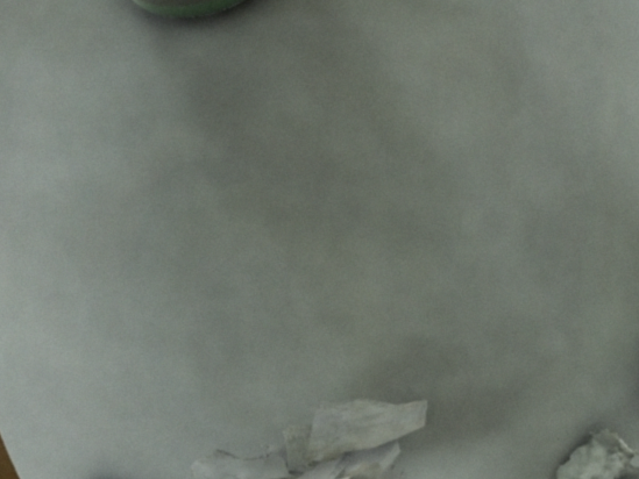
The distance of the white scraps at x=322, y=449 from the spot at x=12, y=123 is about 179 millimetres.
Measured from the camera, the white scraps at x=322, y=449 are 89 millimetres away.
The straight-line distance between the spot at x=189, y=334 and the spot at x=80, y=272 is 54 millimetres.
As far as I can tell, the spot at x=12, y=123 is 111 millimetres from the camera.
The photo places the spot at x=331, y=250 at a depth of 134 millimetres.
